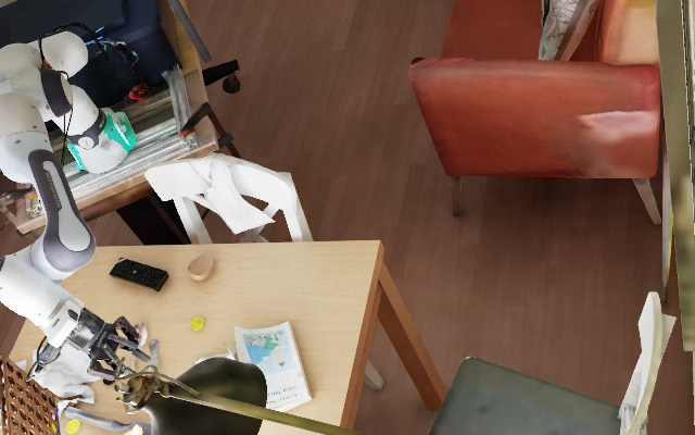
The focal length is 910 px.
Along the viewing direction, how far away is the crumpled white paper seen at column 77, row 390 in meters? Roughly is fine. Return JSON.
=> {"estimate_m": 2.1}
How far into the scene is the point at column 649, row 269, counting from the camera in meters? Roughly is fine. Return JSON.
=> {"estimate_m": 2.7}
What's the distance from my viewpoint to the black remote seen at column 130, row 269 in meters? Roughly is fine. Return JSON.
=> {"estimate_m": 2.2}
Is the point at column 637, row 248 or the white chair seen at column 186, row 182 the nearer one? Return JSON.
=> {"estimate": "white chair seen at column 186, row 182"}
